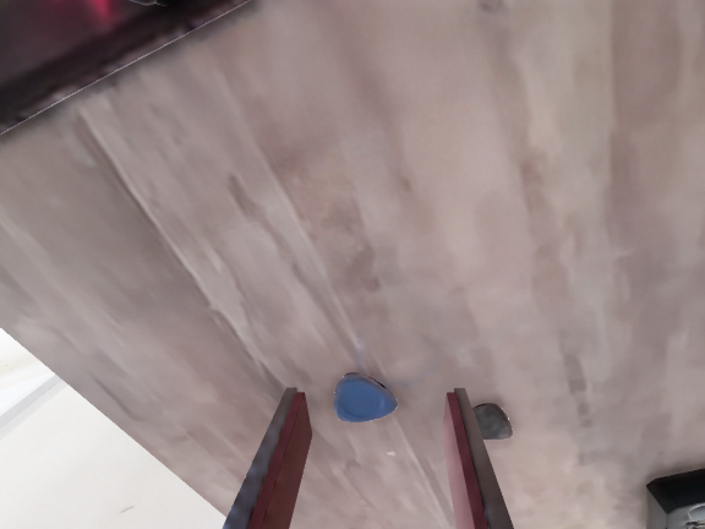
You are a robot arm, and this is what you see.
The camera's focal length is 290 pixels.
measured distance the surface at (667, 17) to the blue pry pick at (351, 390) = 0.161 m
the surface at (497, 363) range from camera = 0.120 m
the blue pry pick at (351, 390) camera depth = 0.132 m
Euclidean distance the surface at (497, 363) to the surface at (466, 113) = 0.101 m
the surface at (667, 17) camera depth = 0.066 m
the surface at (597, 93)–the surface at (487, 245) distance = 0.054 m
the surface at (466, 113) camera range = 0.082 m
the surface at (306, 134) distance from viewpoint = 0.090 m
